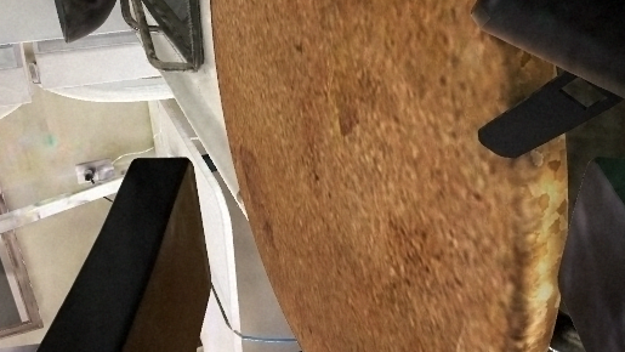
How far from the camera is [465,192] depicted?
0.344 ft

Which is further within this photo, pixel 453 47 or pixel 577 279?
pixel 453 47

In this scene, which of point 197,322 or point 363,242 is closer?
point 197,322

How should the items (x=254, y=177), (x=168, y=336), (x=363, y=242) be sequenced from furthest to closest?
(x=254, y=177), (x=363, y=242), (x=168, y=336)

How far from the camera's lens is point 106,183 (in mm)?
1636

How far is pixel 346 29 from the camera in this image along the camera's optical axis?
0.135 meters

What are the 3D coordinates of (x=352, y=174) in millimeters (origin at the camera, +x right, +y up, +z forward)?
(10, 0, 149)

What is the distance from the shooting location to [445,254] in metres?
0.115

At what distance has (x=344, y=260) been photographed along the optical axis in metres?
0.166

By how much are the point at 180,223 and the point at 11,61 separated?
0.740 m

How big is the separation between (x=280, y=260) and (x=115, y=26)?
605mm

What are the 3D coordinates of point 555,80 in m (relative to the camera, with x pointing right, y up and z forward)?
(0.027, 0.011, 0.068)

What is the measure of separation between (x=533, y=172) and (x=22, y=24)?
0.728 metres

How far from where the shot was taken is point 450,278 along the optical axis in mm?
116

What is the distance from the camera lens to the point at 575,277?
74 mm

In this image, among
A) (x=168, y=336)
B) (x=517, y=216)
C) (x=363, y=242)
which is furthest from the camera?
(x=363, y=242)

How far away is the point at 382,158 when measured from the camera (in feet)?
0.432

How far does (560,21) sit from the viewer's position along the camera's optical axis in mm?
26

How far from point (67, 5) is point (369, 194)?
385 millimetres

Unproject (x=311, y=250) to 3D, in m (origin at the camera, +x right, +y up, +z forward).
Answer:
(0.000, -0.023, 0.190)

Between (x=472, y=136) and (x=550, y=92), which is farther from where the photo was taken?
(x=472, y=136)

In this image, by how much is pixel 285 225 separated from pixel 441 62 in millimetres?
116
